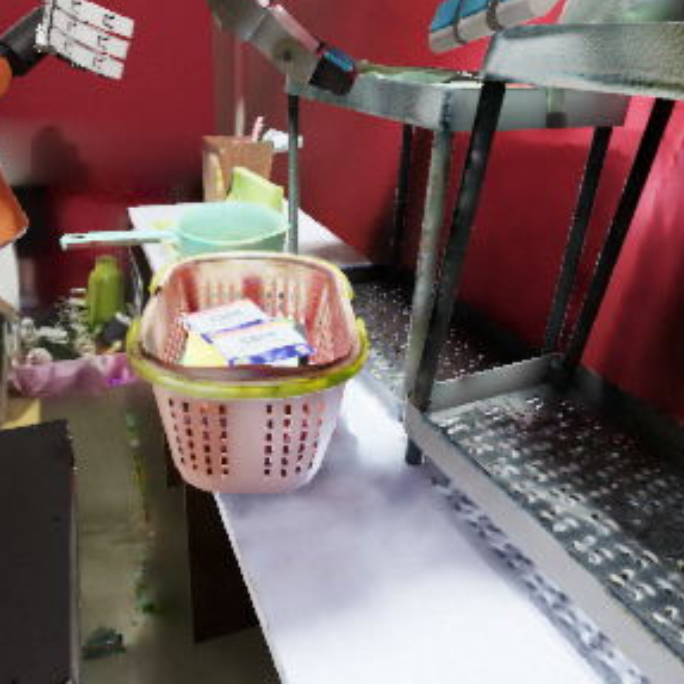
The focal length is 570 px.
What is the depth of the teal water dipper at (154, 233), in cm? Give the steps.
Physical size ≈ 28.9 cm
Opposite edges: (62, 240), (287, 224)
Size in the image = √((287 − 62)² + (240 − 224)²) = 226 px
Depth = focal length × physical size ÷ size in the image = 570 × 28.9 ÷ 226 = 72.9 cm
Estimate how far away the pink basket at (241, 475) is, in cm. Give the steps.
Physical size ≈ 16.6 cm
Opposite edges: (134, 371), (359, 371)
Size in the image = 359 − 134 = 225 px
Depth = focal length × physical size ÷ size in the image = 570 × 16.6 ÷ 225 = 42.1 cm
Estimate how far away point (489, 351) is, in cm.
71.2
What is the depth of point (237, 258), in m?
0.638
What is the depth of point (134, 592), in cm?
118.1
